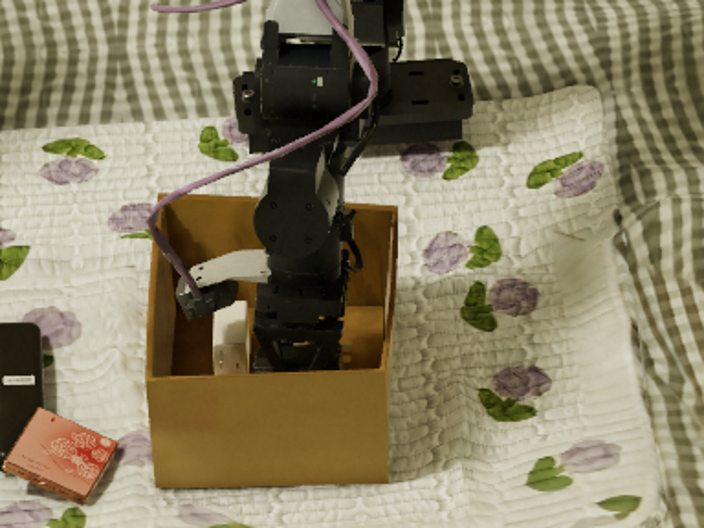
Of the surface at (x=490, y=24) and the pink compact at (x=59, y=462), which lies nearer to the camera?
[a] the pink compact at (x=59, y=462) [b] the surface at (x=490, y=24)
-> a
Check whether the distance from the camera to the surface at (x=530, y=123) exceeds 5 meters.
[a] Yes [b] No
-> b
how far away is the surface at (x=116, y=354) from the camera in this shot
[a] 1.6 meters [b] 10.0 meters [c] 5.4 meters [d] 2.9 meters
-> d
